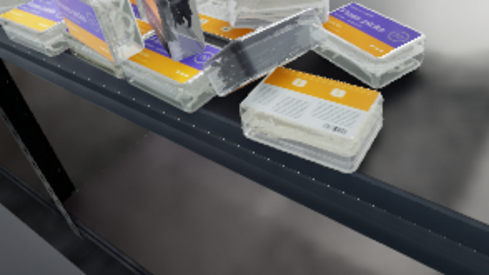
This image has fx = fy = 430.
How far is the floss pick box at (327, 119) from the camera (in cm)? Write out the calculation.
Real size ≈ 9.0 cm
Endpoints: (251, 92), (375, 137)
Size in pixels = √((375 − 251)² + (137 − 92)²) = 132 px
Distance from the camera = focal length × real size / size in pixels = 430 × 9.0 / 132 = 29.3 cm
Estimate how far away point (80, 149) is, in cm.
105.1
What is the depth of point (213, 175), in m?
0.931
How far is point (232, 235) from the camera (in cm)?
80.7
